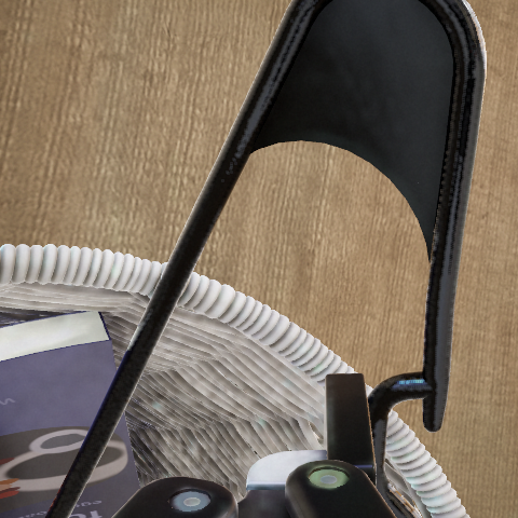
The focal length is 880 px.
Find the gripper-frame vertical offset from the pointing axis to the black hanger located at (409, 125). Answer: Go 5.2 centimeters up.
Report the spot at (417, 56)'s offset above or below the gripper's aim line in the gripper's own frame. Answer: Move 6.7 centimeters up.
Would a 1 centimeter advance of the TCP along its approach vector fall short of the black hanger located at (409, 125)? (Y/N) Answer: Y
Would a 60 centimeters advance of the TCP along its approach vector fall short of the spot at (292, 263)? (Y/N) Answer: N
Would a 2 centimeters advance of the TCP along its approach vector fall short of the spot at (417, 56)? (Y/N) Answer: Y
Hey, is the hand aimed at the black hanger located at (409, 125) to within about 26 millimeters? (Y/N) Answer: N
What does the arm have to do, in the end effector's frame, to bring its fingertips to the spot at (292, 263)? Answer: You'd move 4.1 centimeters left, 7.0 centimeters down and 35.5 centimeters forward.
